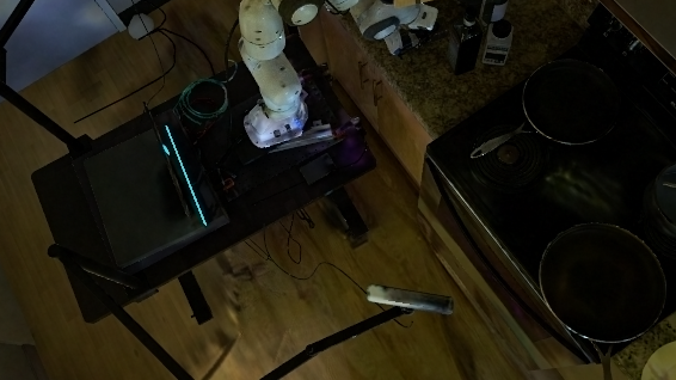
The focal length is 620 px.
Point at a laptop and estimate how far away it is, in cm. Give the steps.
Pixel: (143, 195)
Endpoints: (95, 199), (182, 165)
Size in the image = √((182 - 95)² + (199 - 165)²) = 93 px
True size ≈ 30.4 cm
Distance = focal length · true size / size in the image = 620 · 30.4 / 93 = 202.7 cm
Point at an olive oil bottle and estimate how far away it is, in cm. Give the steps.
Pixel: (468, 49)
Endpoints: (449, 43), (479, 48)
Size in the image = √((479 - 449)² + (48 - 43)²) = 30 px
True size ≈ 9.5 cm
Distance = focal length · true size / size in the image = 620 · 9.5 / 30 = 196.3 cm
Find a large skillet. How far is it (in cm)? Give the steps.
Pixel: (613, 298)
Endpoints: (562, 324), (654, 252)
Size in the image = √((654 - 562)² + (324 - 252)²) = 117 px
True size ≈ 30.9 cm
Distance = focal length · true size / size in the image = 620 · 30.9 / 117 = 163.7 cm
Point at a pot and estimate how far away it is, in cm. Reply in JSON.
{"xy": [655, 213], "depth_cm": 166.2}
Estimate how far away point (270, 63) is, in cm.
172.2
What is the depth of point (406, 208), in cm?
282.4
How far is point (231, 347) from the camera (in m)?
2.71
